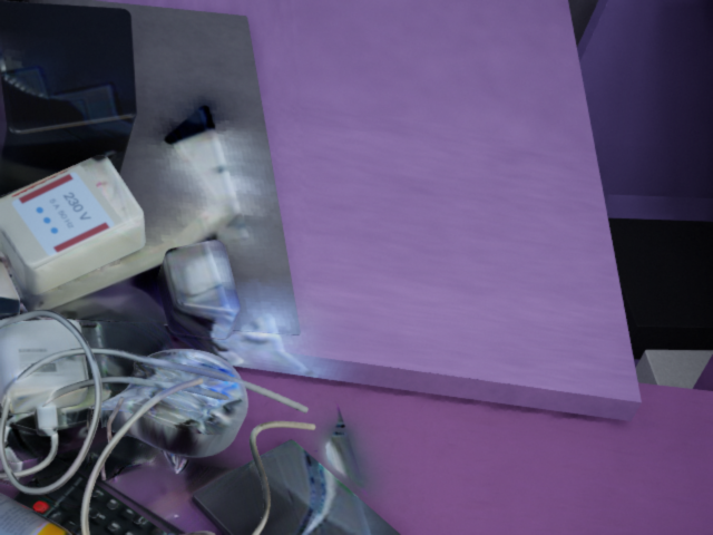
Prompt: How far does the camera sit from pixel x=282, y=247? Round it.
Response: 5 feet

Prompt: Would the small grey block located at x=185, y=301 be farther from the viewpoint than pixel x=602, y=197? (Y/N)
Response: N

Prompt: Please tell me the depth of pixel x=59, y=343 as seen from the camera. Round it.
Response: 4 feet

